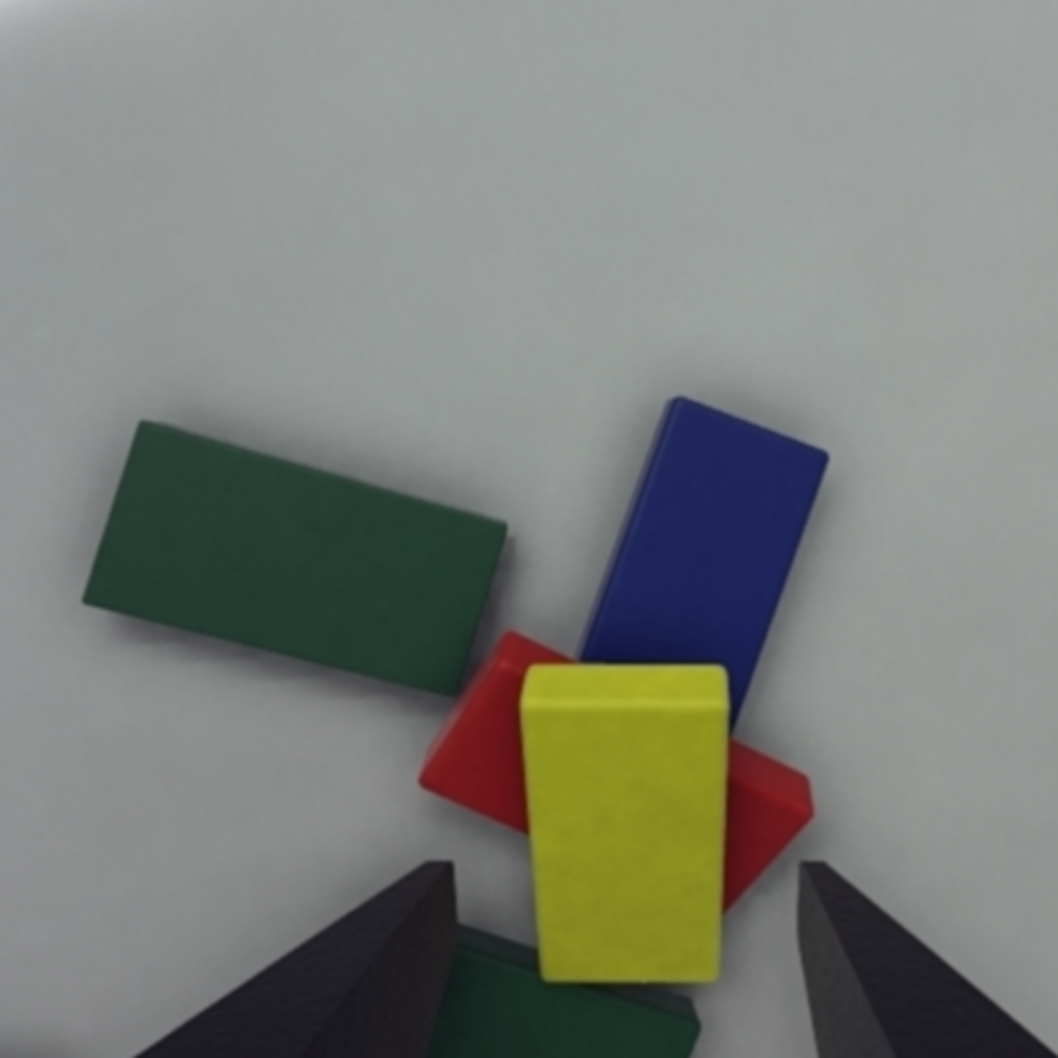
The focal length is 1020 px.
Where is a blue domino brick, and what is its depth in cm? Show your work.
Position in the image: (693, 555)
Edge pixels: (619, 534), (782, 593)
Size in the image = sqrt((782 - 619)**2 + (593 - 534)**2) = 173 px
Physical size ~ 2.2 cm
Distance from the camera = focal length * physical size / size in the image = 1020 * 2.2 / 173 = 13.0 cm
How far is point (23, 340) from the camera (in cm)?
11.7
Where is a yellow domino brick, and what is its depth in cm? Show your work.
Position in the image: (664, 821)
Edge pixels: (530, 823), (724, 823)
Size in the image = 724 - 530 = 194 px
Physical size ~ 2.1 cm
Distance from the camera = focal length * physical size / size in the image = 1020 * 2.1 / 194 = 11.0 cm
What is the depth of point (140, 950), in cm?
12.0
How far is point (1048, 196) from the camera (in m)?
0.140
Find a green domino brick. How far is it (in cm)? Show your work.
Position in the image: (247, 529)
Edge pixels: (111, 509), (481, 615)
Size in the image = sqrt((481 - 111)**2 + (615 - 509)**2) = 385 px
Physical size ~ 4.2 cm
Distance from the camera = focal length * physical size / size in the image = 1020 * 4.2 / 385 = 11.1 cm
